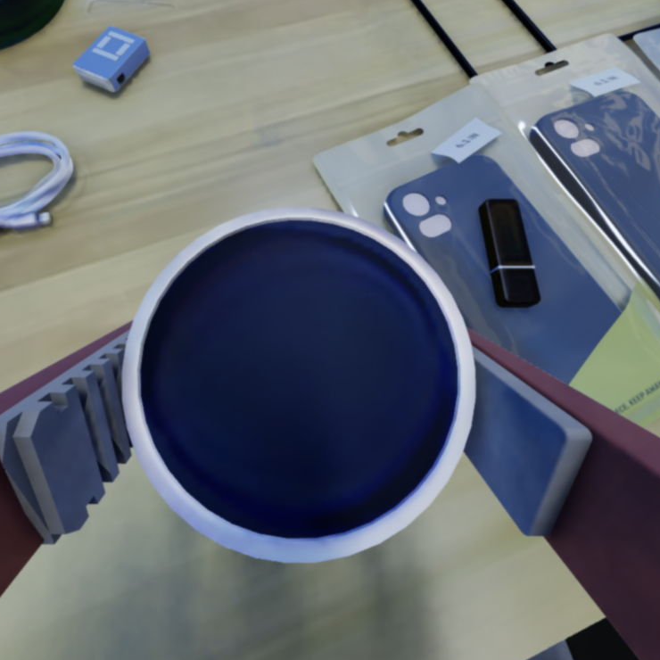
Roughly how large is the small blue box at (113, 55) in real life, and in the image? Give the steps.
True span ≈ 4.3 cm
Edges: (90, 82), (133, 34)
Span in pixels = √((133 - 90)² + (82 - 34)²) = 64 px
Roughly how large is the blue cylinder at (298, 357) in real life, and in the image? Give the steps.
True span ≈ 6.0 cm
Edges: (298, 206), (298, 562)
Span in pixels = 562 - 206 = 356 px
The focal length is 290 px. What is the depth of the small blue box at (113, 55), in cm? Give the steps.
Distance from the camera = focal length · true span / span in pixels = 290 · 4.3 / 64 = 19.5 cm
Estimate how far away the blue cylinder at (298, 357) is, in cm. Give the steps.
Distance from the camera = focal length · true span / span in pixels = 290 · 6.0 / 356 = 4.9 cm
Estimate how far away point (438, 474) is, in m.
0.05
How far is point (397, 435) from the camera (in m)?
0.05
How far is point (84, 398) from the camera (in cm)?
4.3
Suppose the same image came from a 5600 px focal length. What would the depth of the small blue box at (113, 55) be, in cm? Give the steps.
Distance from the camera = focal length · true span / span in pixels = 5600 · 4.3 / 64 = 376.2 cm
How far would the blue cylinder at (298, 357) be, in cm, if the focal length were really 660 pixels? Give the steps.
Distance from the camera = focal length · true span / span in pixels = 660 · 6.0 / 356 = 11.1 cm
